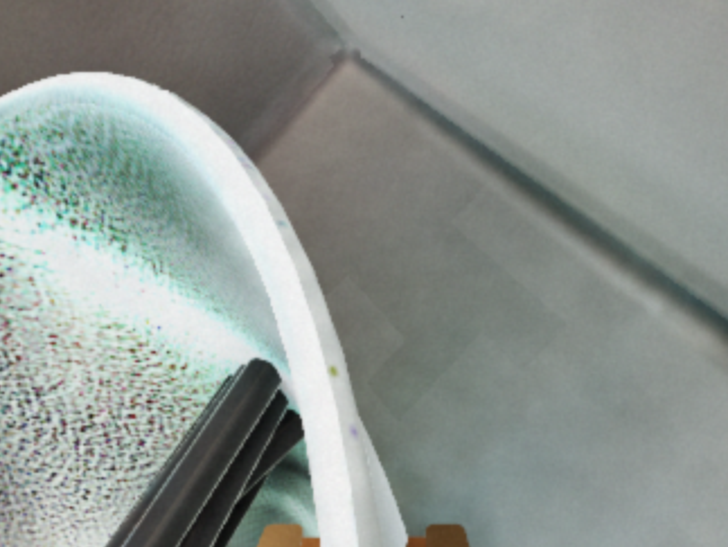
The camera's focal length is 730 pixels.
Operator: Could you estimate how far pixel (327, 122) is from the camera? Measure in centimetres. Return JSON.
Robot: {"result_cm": 25.4}
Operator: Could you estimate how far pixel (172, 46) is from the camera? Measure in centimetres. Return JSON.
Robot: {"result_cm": 23.3}
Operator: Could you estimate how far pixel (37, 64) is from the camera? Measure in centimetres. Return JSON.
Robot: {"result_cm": 21.7}
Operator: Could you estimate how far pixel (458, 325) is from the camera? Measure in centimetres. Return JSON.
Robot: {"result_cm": 19.3}
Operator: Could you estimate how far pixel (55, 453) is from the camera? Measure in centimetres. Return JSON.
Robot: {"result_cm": 19.8}
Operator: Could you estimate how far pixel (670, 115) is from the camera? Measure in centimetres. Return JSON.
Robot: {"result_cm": 10.3}
